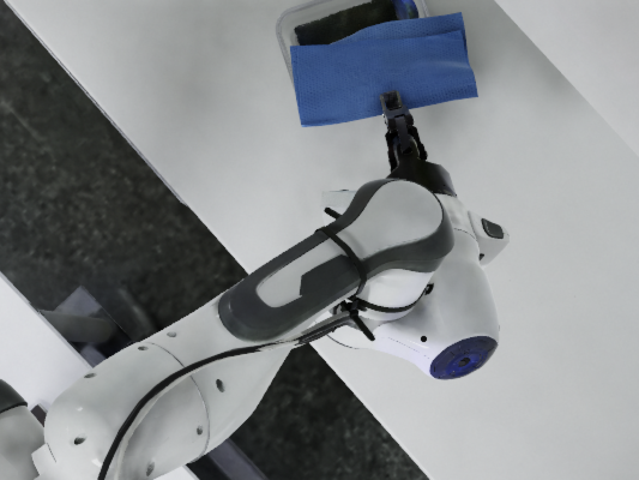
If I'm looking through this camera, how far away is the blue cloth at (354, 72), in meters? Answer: 1.73 metres
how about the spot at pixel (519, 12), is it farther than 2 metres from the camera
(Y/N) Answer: N
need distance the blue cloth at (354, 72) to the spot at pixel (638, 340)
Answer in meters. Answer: 0.45 metres
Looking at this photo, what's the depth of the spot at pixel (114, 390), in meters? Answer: 1.27 metres
